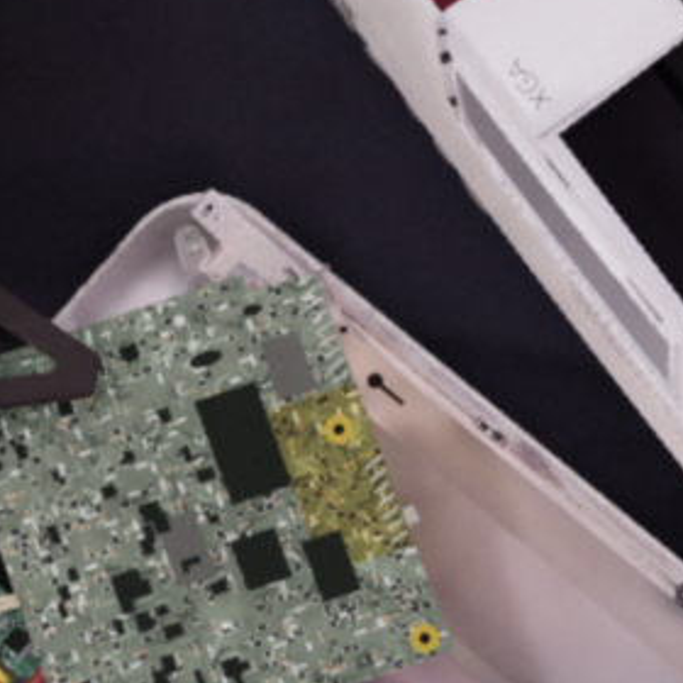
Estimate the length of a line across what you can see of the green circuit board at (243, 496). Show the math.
Real size ≈ 13.5 cm
Edge pixels: (9, 581), (379, 448)
Size in pixels = sqrt((379 - 9)^2 + (581 - 448)^2) = 393 px
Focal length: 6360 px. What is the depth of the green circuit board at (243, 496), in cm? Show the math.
Distance = focal length * real size / size in pixels = 6360 * 13.5 / 393 = 218.5 cm
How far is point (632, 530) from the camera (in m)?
2.27
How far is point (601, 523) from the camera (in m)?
2.27
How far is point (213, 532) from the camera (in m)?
2.17
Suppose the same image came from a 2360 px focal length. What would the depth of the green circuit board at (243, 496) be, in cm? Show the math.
Distance = focal length * real size / size in pixels = 2360 * 13.5 / 393 = 81.1 cm
